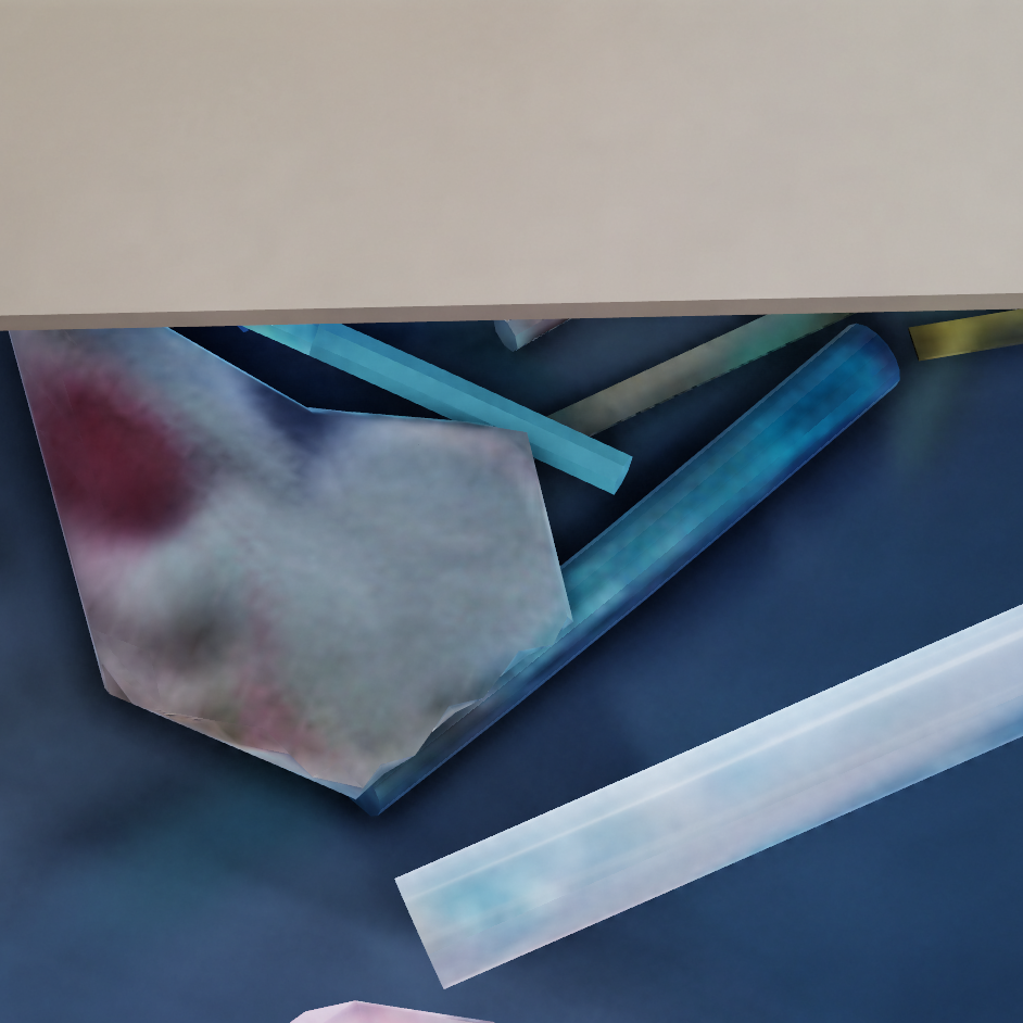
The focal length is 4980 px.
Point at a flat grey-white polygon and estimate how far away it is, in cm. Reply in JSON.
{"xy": [216, 500], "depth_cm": 54.8}
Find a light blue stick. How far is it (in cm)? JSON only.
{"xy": [350, 358], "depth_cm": 56.6}
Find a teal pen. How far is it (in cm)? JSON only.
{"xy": [682, 517], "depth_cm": 56.3}
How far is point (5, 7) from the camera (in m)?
0.55
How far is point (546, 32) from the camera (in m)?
0.53
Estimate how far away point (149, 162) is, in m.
0.53
